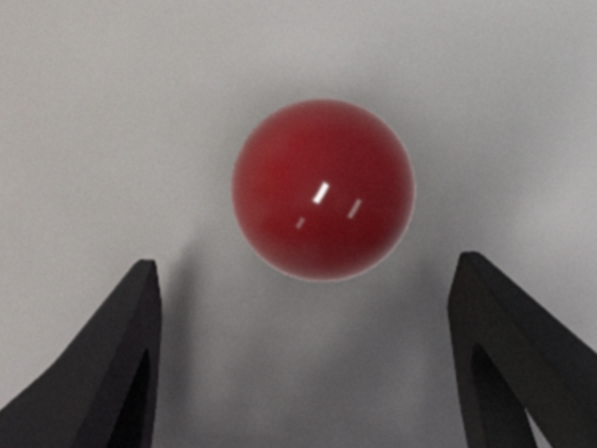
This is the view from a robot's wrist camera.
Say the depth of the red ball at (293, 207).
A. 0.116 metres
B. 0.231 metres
A
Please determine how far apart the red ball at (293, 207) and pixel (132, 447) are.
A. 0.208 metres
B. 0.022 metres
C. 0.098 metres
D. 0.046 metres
D
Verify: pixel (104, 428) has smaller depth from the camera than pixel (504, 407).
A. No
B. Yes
B
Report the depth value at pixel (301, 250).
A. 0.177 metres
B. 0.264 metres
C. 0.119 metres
C
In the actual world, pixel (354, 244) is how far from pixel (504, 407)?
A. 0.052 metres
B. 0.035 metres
B
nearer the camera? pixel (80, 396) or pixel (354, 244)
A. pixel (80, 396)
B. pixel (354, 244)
A
